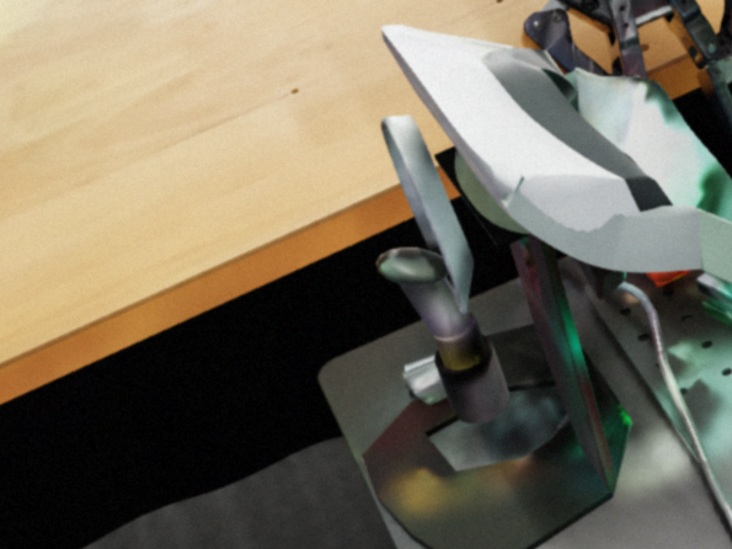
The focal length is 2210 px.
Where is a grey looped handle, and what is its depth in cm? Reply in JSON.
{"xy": [427, 284], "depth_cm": 112.1}
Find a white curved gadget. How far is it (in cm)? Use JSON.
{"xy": [572, 175], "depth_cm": 97.5}
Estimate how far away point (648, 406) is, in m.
1.15
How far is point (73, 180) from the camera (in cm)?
141.2
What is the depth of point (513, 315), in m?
1.23
